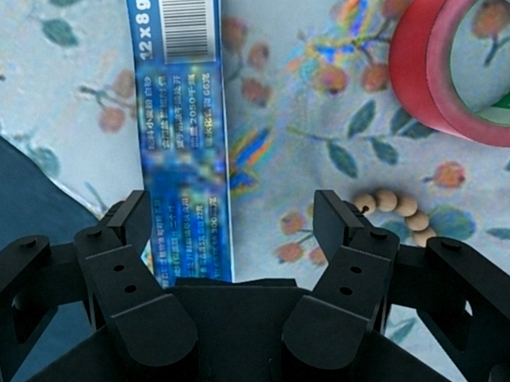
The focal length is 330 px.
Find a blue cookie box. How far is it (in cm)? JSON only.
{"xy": [168, 36], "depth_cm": 16.9}
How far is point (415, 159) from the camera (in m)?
0.231
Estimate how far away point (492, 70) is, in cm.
21.6
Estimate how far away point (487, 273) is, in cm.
8.4
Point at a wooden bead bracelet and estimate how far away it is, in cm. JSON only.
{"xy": [361, 201], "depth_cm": 22.7}
